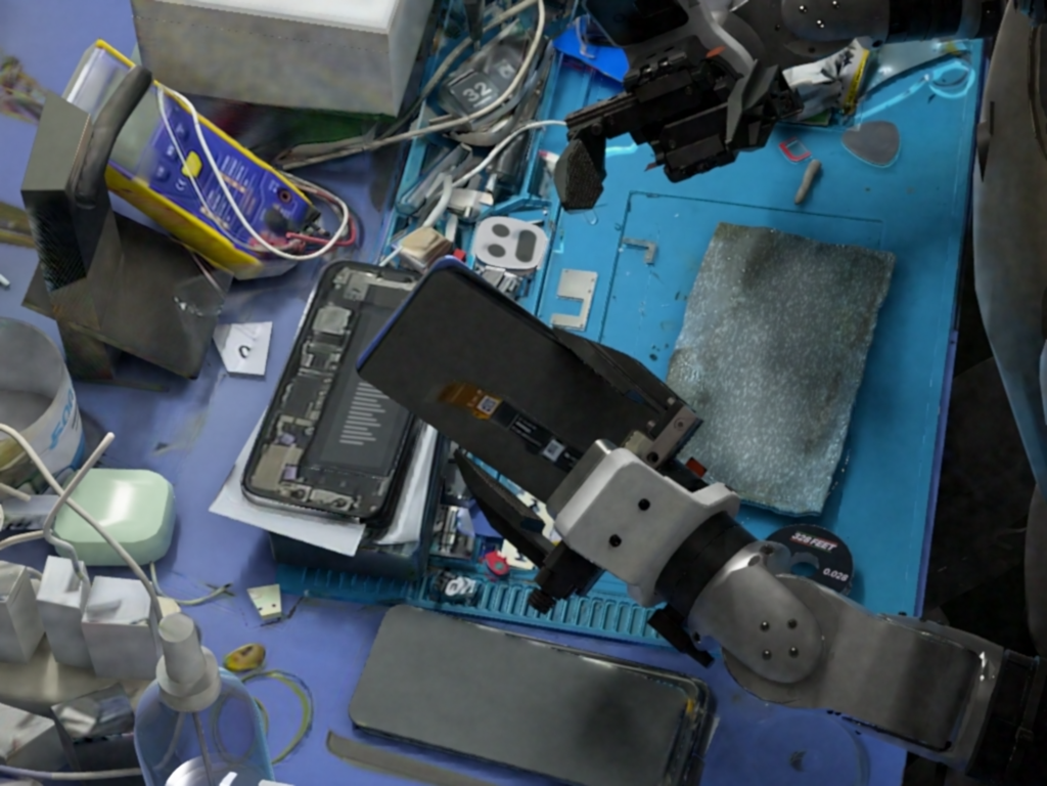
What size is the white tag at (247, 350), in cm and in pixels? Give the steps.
Real size ≈ 2.7 cm
Edge pixels: (218, 350), (268, 350)
Apparent size = 268 - 218 = 50 px
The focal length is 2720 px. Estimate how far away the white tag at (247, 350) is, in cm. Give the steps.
Distance = focal length * real size / apparent size = 2720 * 2.7 / 50 = 146.9 cm
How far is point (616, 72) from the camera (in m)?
1.550
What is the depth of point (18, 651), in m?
1.314
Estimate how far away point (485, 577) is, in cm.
136.7
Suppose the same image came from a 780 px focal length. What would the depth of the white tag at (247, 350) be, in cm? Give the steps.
Distance = focal length * real size / apparent size = 780 * 2.7 / 50 = 42.1 cm
